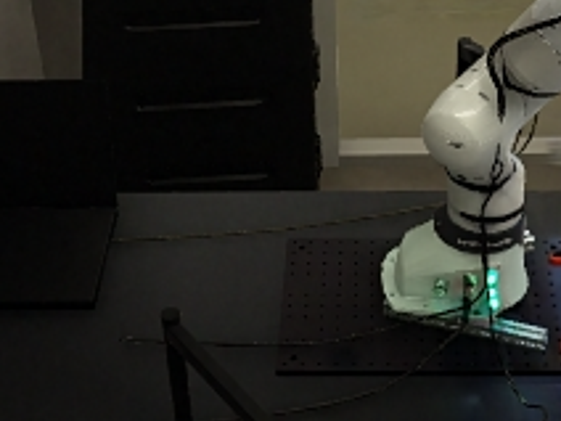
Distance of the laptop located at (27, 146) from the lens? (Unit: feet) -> 8 feet
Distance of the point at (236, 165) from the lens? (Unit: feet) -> 11 feet
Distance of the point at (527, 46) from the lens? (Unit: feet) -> 6 feet
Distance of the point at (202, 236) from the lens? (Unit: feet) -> 8 feet
